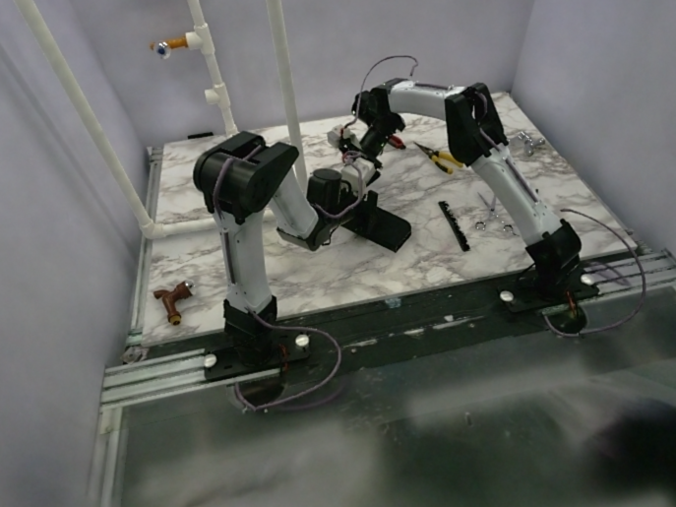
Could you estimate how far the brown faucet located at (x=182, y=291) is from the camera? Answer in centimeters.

92 centimetres

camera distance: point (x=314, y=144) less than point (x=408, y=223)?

no

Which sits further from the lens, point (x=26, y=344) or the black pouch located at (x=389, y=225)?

the black pouch located at (x=389, y=225)

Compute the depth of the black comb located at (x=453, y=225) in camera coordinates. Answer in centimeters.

104 centimetres

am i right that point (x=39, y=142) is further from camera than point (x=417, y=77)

no

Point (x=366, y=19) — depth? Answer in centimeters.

120 centimetres

